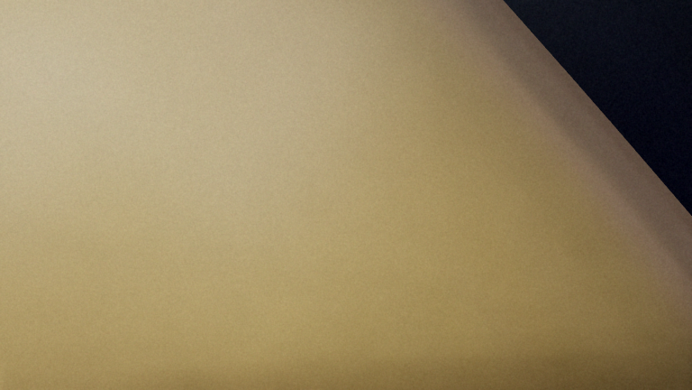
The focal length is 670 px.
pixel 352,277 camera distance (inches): 5
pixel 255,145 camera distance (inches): 5
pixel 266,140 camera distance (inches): 5
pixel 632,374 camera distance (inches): 5
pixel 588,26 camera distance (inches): 50
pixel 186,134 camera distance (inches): 5
